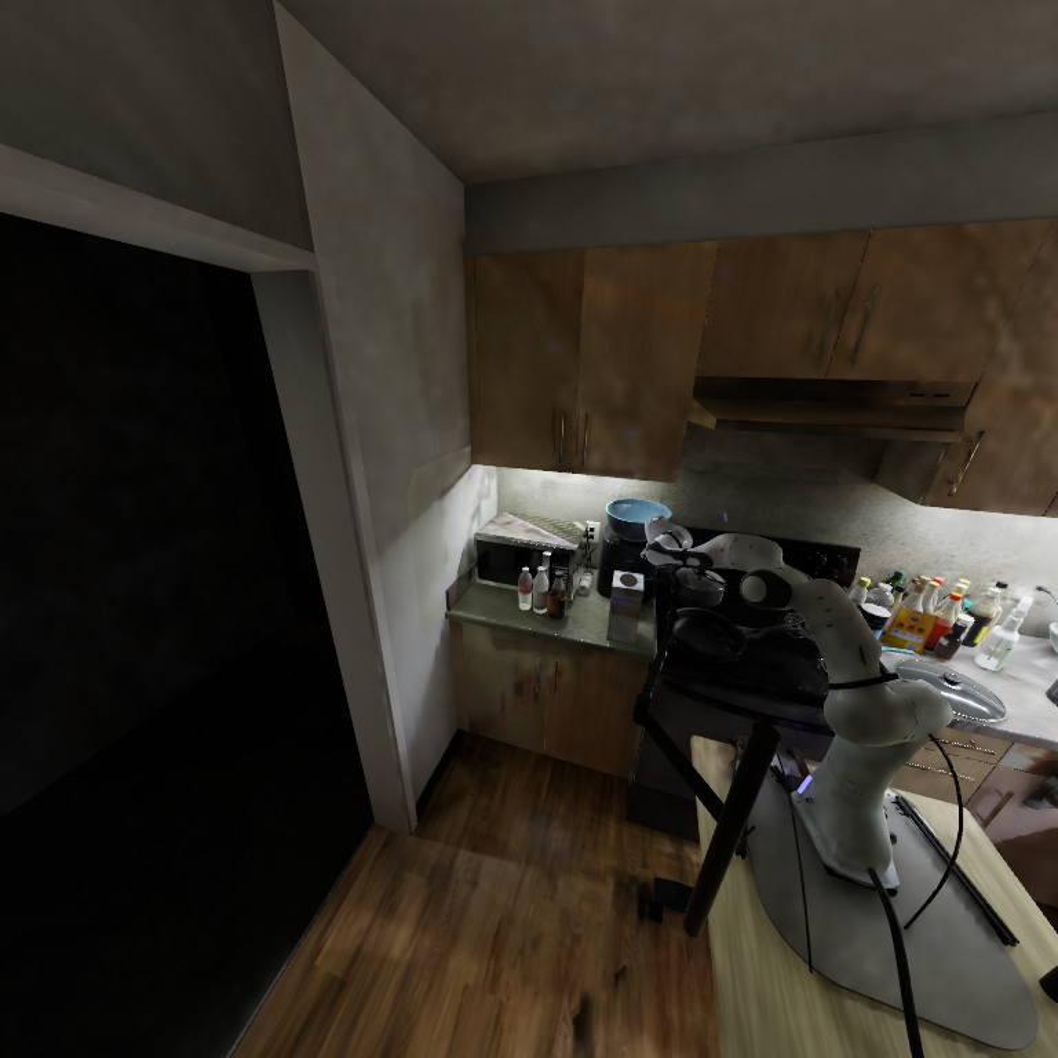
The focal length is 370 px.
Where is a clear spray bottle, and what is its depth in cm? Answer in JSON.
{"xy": [991, 657], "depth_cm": 133.3}
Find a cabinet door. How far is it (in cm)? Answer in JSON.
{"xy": [520, 701], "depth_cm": 172.2}
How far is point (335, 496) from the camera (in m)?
0.98
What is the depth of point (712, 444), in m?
1.60
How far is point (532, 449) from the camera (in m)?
1.54
